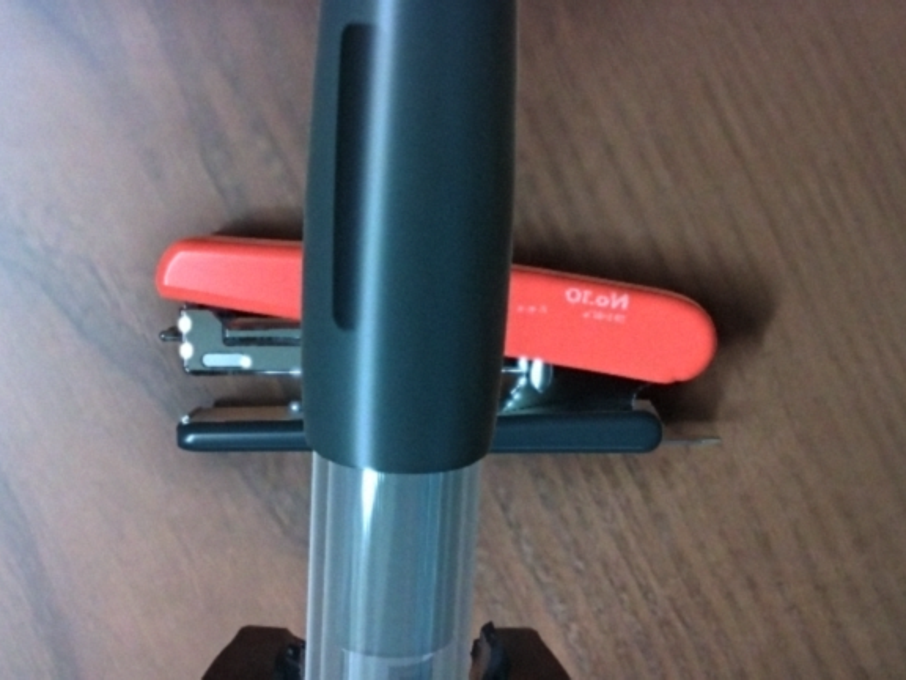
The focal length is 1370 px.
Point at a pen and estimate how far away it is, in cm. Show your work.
Pixel: (422, 392)
Edge pixels: (300, 336), (504, 343)
Span in the image = √((504 - 300)² + (343 - 336)²) = 204 px
Real span ≈ 1.1 cm
Depth = focal length · real span / span in the image = 1370 · 1.1 / 204 = 7.4 cm
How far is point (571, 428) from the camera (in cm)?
24.9
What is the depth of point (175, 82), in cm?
26.8
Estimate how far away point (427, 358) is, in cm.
7.3
